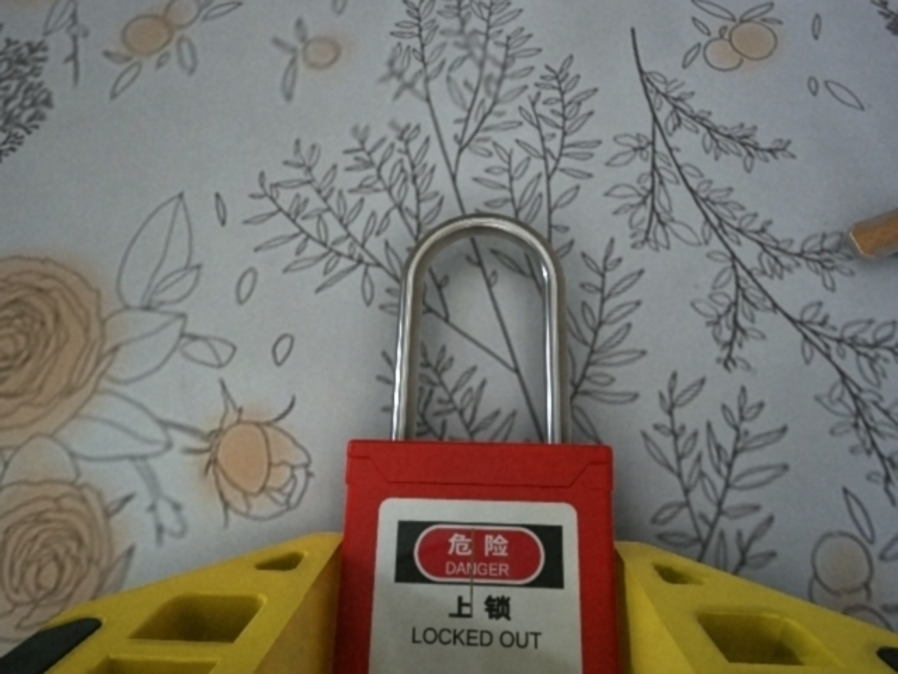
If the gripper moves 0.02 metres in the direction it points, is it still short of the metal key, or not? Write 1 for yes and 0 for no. 1
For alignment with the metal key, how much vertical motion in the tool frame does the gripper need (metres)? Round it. up 0.04 metres
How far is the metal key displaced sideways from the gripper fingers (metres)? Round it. right 0.07 metres
